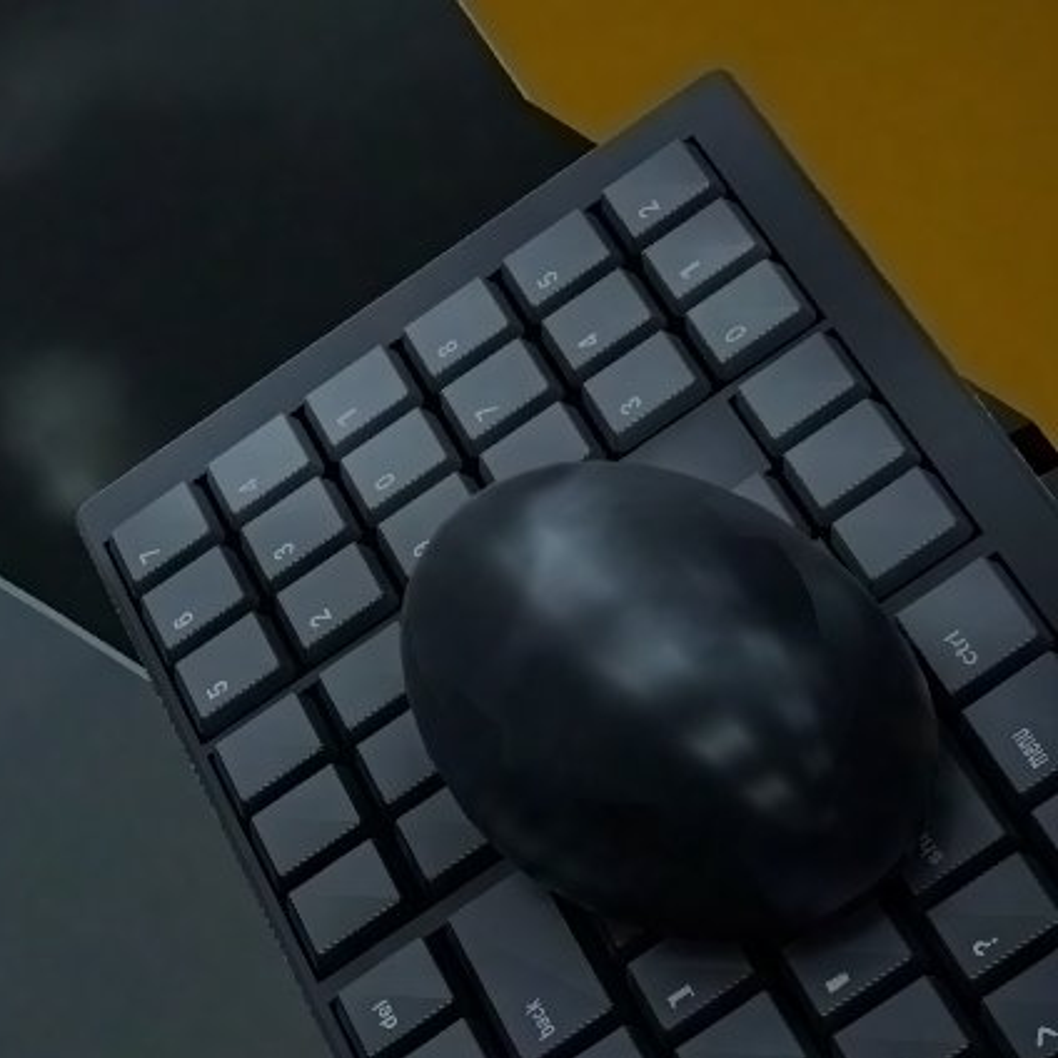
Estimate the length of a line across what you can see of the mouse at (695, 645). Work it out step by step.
Actual span ≈ 6.1 cm
Edges: (568, 900), (765, 506)
Span in pixels = √((765 − 568)² + (900 − 506)²) = 441 px
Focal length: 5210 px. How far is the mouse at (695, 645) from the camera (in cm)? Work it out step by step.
Depth = focal length × actual span ÷ span in pixels = 5210 × 6.1 ÷ 441 = 72.1 cm
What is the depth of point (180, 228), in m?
1.10
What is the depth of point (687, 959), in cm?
70.8
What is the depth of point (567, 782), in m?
0.70
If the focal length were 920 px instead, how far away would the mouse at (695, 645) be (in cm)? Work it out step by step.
Depth = focal length × actual span ÷ span in pixels = 920 × 6.1 ÷ 441 = 12.7 cm
